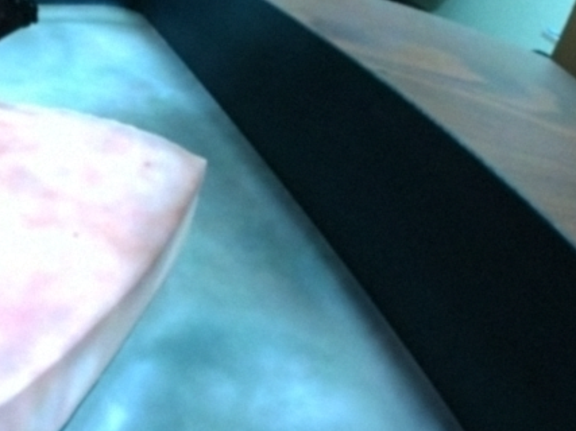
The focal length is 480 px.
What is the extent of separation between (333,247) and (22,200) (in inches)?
2.67

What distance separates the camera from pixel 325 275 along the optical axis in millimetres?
103

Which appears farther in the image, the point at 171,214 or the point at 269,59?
the point at 269,59

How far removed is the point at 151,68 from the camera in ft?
0.511

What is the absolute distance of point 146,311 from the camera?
0.265 feet

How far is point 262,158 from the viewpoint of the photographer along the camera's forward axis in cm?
12.6

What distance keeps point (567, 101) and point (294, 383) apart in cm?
38.7

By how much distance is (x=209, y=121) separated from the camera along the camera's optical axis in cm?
13.8

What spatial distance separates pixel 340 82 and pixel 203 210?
4.2 centimetres

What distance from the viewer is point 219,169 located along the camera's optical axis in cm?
12.1

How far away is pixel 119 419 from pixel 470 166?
0.231 ft

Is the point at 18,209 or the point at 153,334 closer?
the point at 18,209

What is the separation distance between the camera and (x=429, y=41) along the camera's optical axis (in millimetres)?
354

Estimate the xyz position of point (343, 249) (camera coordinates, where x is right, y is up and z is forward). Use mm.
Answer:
(12, -7, 104)

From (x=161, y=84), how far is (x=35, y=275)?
112 millimetres

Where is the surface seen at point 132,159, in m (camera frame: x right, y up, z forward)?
(-0.024, 0.009, 0.071)

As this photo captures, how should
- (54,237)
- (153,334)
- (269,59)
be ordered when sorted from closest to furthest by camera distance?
(54,237), (153,334), (269,59)

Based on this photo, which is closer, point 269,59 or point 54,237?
point 54,237

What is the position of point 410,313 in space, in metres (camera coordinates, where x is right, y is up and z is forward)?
(0.024, -0.019, 0.090)

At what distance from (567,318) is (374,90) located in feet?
0.193

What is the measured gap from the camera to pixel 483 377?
77mm

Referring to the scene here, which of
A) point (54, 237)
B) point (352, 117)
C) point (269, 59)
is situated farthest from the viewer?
point (269, 59)

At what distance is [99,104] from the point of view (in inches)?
5.02
